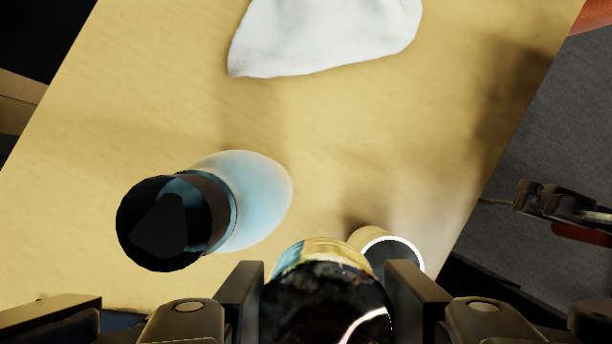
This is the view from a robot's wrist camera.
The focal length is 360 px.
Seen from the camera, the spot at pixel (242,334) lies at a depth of 7.1 cm.
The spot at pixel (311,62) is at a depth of 37.4 cm.
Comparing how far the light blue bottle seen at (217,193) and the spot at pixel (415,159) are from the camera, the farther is the spot at pixel (415,159).
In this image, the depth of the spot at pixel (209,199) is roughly 12.3 cm.
